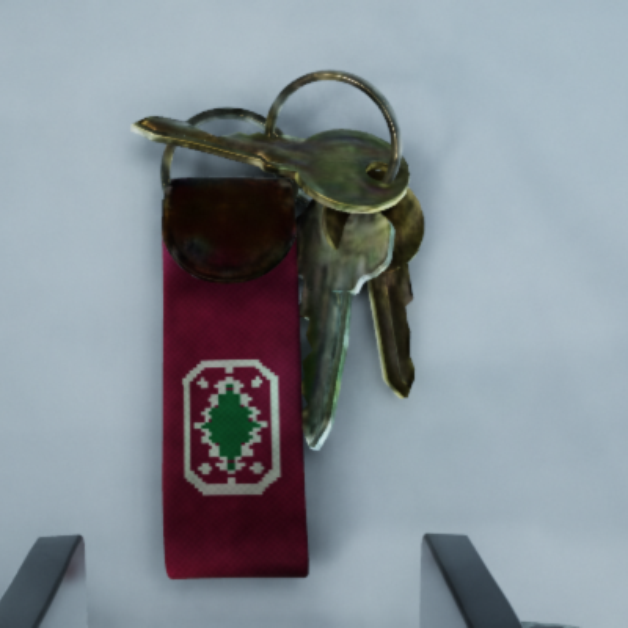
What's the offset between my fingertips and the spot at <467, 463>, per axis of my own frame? right by 4.4 cm, up by 0.5 cm, forward by 4.9 cm
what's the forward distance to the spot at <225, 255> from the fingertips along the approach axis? 5.5 cm
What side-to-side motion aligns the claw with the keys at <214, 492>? left by 0.7 cm
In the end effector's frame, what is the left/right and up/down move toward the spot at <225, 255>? left by 0.5 cm, up by 4.7 cm
